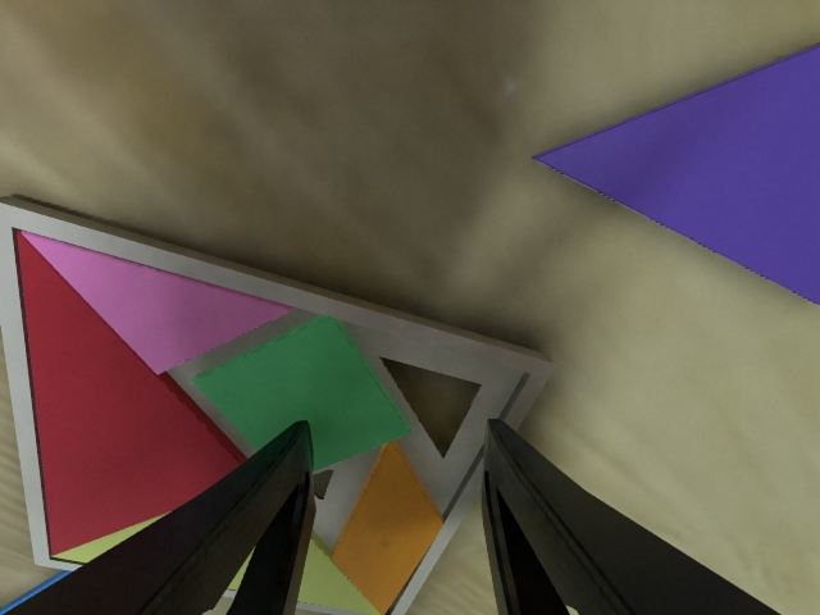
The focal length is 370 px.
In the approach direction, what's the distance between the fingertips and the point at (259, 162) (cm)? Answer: 1.0cm.
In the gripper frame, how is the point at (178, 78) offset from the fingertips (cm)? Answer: Left 4.0cm, up 8.1cm and forward 0.9cm.
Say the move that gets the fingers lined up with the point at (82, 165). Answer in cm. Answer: Left 6.4cm and up 6.6cm.
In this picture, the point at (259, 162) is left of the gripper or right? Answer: Left.
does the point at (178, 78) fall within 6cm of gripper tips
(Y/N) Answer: N.
